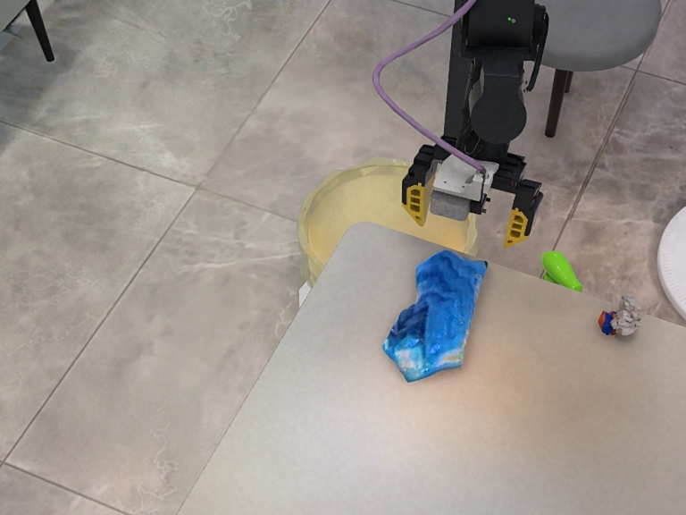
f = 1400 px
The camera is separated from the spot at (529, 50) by 4.8 feet.
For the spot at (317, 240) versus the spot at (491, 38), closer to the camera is the spot at (491, 38).
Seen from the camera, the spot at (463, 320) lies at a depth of 5.2 feet.
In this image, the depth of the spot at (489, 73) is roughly 4.6 feet.
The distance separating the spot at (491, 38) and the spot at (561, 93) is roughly 3.2 feet.
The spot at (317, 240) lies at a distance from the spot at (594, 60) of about 1.8 feet.
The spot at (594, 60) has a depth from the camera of 7.2 feet.
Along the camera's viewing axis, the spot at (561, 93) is 7.9 feet out.
